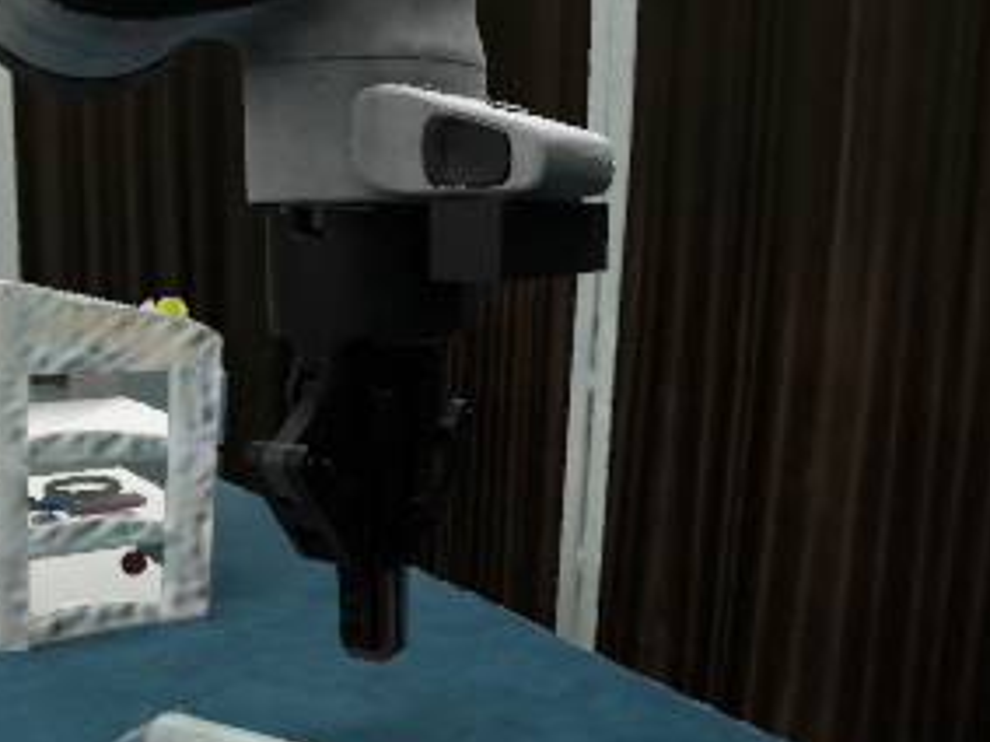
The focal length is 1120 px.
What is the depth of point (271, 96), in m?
0.38
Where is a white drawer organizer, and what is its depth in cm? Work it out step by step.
Position in the image: (106, 470)
Endpoints: (78, 294), (78, 636)
Span in the image = 636 − 294 = 342 px
Actual span ≈ 23.3 cm
Distance = focal length × actual span / span in the image = 1120 × 23.3 / 342 = 76.3 cm
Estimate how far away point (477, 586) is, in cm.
133.1
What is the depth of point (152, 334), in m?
0.77
